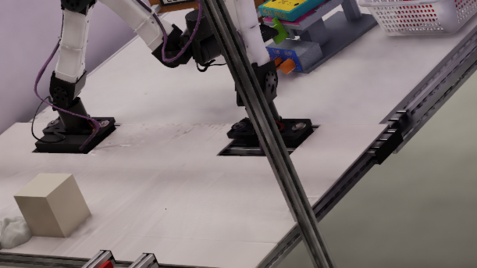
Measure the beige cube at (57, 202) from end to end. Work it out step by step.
Physical span ≈ 13.4 cm
Opposite edges: (25, 219), (81, 191)
Span in pixels = √((81 - 25)² + (219 - 191)²) = 63 px
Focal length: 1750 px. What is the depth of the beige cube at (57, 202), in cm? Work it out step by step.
Depth = focal length × physical span / span in pixels = 1750 × 13.4 / 63 = 372.2 cm
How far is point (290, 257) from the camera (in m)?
4.891
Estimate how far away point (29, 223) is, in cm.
372.9
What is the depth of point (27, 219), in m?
3.727
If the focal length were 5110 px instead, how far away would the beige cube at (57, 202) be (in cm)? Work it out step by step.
Depth = focal length × physical span / span in pixels = 5110 × 13.4 / 63 = 1086.9 cm
